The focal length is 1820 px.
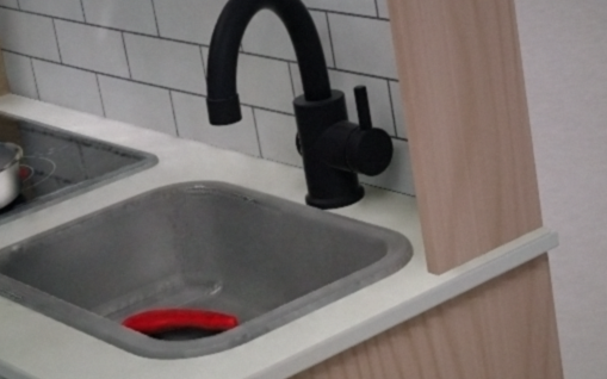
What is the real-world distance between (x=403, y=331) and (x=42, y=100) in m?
0.568

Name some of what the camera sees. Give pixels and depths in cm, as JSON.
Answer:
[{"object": "fork", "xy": [175, 318], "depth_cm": 111.4}, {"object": "tap spout", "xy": [304, 44], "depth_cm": 107.7}, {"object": "tap lever", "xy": [375, 160], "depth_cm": 107.3}]

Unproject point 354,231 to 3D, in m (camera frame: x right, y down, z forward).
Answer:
(0.030, 0.024, 1.053)

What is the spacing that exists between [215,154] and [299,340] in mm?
338

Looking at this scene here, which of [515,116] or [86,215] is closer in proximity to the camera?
[515,116]

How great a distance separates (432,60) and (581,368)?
1.492 m

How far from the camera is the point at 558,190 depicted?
9.904 ft

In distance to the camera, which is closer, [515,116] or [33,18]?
[515,116]

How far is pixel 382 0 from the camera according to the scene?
106.4 cm

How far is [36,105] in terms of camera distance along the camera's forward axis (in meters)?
1.442

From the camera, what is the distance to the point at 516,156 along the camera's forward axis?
1.000m

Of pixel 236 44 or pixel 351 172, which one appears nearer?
pixel 236 44

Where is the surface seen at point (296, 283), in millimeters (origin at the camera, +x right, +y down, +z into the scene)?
(-4, 57, 1113)

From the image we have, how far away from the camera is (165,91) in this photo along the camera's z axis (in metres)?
1.294

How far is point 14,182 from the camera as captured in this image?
1.198 meters

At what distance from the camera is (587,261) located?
2.715 meters

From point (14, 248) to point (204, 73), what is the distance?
0.204m

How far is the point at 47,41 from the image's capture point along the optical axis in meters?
1.411
